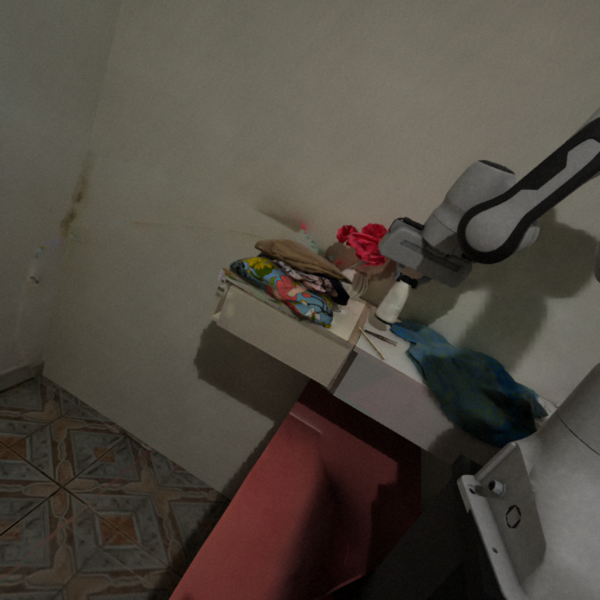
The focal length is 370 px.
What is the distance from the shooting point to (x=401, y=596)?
0.50 meters

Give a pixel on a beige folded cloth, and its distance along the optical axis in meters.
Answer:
(287,255), 0.810 meters

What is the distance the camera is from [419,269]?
2.639ft

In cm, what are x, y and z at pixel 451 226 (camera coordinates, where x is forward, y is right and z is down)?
(71.3, 29.1, -14.1)

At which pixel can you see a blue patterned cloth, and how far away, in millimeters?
(489, 419), 710 millimeters

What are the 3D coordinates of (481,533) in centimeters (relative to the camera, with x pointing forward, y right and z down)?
(39.9, 19.4, 24.9)

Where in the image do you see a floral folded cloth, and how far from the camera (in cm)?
(276, 282), 76.7 cm

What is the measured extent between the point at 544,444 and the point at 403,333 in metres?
0.51

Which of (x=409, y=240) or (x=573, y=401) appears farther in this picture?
(x=409, y=240)

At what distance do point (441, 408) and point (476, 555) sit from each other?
37.1 cm

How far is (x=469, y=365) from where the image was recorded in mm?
854

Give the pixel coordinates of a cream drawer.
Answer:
(276,331)

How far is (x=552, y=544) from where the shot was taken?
1.134 feet

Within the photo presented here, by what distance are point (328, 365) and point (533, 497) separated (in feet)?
1.42

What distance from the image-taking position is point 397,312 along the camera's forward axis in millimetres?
850

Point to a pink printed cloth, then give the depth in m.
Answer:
[313,280], 0.785 m

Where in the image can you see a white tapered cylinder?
(393, 301)

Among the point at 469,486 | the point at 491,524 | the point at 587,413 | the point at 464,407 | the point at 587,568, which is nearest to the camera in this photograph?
the point at 587,568

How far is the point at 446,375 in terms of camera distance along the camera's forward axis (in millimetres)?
801

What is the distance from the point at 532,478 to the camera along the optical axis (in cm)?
40.0

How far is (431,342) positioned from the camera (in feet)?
3.05

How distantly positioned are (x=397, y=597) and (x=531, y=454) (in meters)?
0.28

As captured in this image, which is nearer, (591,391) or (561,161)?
(591,391)
